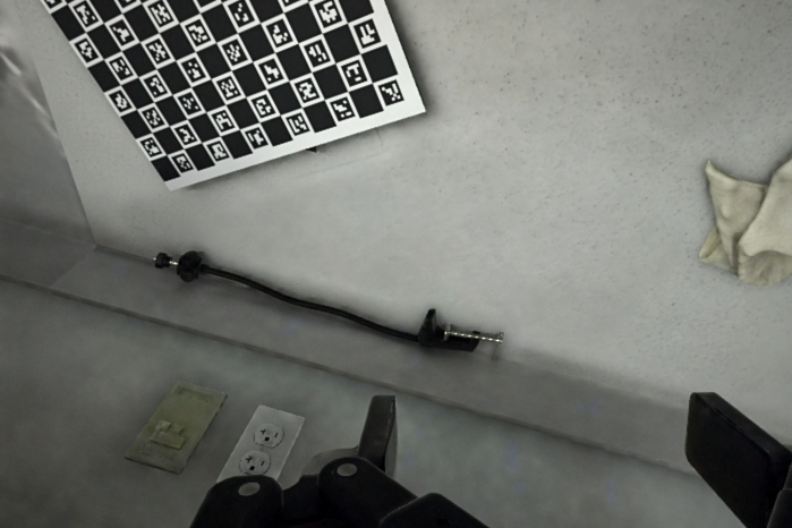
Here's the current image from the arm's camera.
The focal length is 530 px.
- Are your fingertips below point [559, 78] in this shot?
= Yes
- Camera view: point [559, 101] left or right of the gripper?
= right
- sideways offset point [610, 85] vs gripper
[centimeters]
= right 14.6
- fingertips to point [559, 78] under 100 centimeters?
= Yes
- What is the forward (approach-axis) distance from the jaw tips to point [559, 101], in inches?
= 16.1
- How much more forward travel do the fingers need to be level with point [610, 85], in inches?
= 15.4
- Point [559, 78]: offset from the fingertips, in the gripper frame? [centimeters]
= right 9.7, up 15.9 and forward 39.9
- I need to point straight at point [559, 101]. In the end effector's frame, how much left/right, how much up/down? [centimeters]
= right 10.1 and up 13.8
